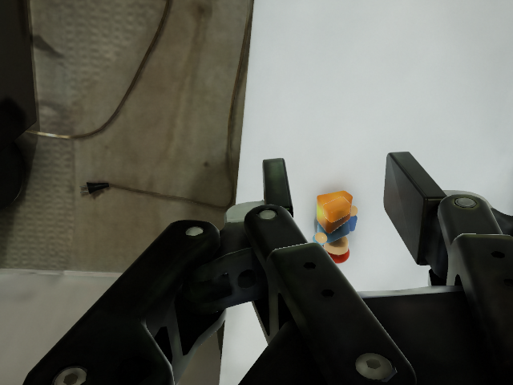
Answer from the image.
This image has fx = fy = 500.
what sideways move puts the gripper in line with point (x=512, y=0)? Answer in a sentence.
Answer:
It comes to 0.079 m to the right.
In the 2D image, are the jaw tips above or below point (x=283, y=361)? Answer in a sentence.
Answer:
The jaw tips appear above point (x=283, y=361) in the 2D image.
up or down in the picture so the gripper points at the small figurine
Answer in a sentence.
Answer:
The gripper should go down.
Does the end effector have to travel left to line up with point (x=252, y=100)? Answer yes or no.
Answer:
Yes.
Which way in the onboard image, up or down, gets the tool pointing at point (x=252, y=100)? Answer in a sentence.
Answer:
Nudge it up.
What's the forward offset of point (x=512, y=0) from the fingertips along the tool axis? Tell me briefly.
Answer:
Roughly 0.054 m ahead of the tips.
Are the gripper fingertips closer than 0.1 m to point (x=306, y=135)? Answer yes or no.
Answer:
Yes.
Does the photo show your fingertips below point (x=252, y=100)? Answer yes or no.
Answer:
Yes.
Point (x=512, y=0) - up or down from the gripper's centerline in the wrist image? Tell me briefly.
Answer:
Looks like up.
